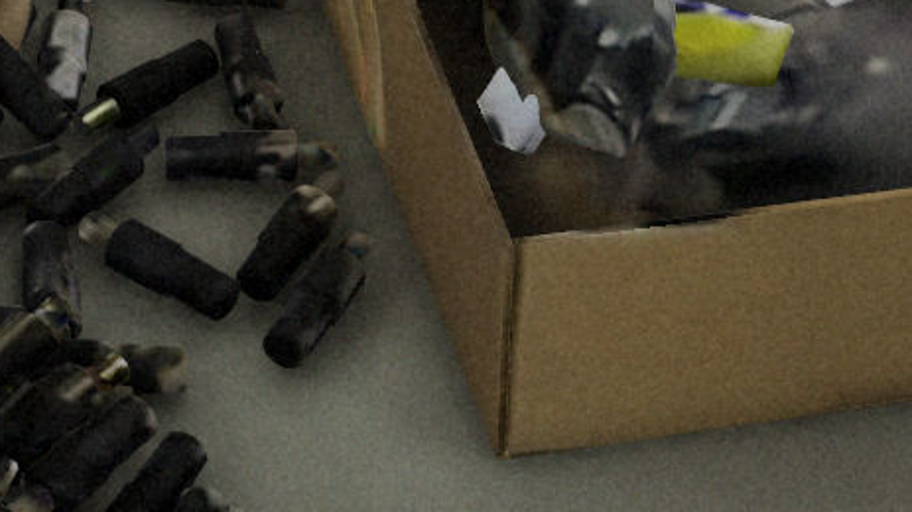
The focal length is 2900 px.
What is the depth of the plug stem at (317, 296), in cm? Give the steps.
Real size ≈ 1.7 cm
Edge pixels: (297, 283), (342, 314)
Size in pixels = √((342 - 297)² + (314 - 283)²) = 55 px
Distance from the camera = focal length · real size / size in pixels = 2900 · 1.7 / 55 = 89.6 cm
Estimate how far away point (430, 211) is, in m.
0.92
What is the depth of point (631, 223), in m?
0.85
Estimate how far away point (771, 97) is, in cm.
88.9
